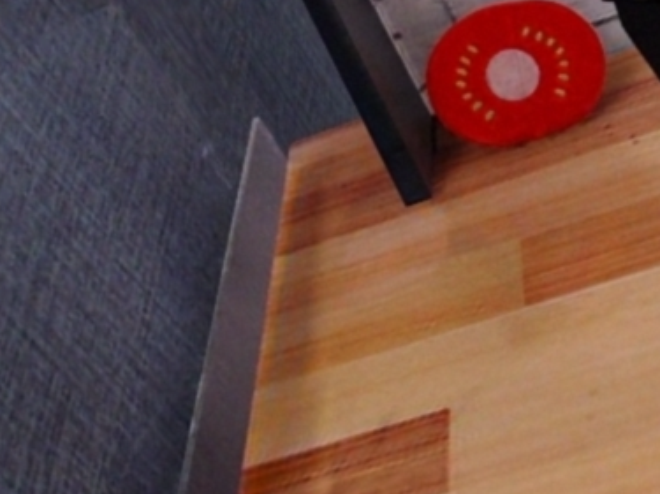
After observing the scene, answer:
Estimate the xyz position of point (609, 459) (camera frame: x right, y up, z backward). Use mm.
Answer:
(72, -55, -370)

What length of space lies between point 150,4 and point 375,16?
17.7 cm

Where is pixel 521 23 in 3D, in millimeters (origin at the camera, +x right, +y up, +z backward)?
(63, 73, -461)

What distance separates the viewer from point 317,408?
1.431 feet

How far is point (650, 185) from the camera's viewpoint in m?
0.436

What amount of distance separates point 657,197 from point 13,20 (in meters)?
0.241

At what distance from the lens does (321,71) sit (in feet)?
2.688

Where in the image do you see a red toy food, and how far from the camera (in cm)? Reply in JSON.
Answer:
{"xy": [537, 51], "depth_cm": 46.4}

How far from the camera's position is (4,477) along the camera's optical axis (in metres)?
0.437

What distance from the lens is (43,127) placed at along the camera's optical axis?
51.7cm

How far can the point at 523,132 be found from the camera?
47.6 cm

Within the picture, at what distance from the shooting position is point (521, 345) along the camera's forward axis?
41.4 centimetres

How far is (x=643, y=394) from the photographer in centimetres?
38.0
